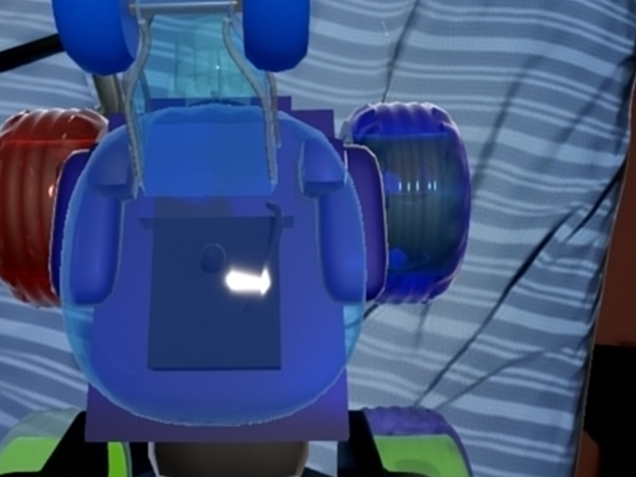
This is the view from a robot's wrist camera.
Prompt: Guess how far point (545,344) is from the lens. (Unit: m)
Response: 0.58

Prompt: dist point (55,37) to point (545,344) in m?
Response: 0.59

Prompt: Is point (117,450) nearer the camera than point (595,45) is?
Response: Yes.

